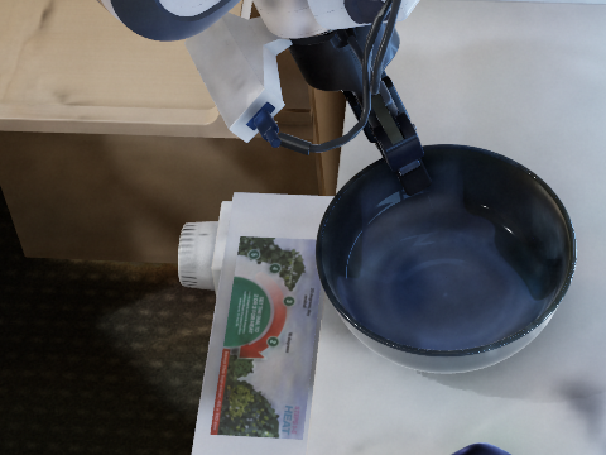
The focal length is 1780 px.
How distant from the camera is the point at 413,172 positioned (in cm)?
134.3

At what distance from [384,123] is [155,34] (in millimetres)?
191

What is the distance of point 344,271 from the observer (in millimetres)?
1327

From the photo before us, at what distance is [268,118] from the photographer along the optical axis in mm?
1188

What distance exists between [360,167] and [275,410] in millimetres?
221

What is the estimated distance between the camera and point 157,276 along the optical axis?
2.320 meters

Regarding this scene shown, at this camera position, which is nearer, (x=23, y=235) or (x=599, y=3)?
(x=599, y=3)

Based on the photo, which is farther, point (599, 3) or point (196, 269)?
point (196, 269)

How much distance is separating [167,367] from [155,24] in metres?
1.128

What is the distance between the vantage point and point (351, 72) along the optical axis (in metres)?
1.248

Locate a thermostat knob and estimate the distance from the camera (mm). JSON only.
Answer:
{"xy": [191, 255], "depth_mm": 1611}

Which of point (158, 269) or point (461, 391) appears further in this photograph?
point (158, 269)

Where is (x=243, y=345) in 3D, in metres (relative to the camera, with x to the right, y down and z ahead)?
(-0.051, 0.101, 1.528)

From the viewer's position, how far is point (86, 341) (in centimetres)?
226.6

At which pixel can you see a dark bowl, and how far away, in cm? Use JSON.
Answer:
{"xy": [428, 293], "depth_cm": 133.1}

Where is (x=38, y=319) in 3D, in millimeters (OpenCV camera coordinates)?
(-339, 117, 2293)

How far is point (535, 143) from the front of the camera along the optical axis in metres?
1.425

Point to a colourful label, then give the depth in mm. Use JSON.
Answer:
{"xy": [282, 358], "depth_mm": 1517}

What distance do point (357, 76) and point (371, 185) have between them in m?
0.119

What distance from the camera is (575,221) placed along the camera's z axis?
1.376 m
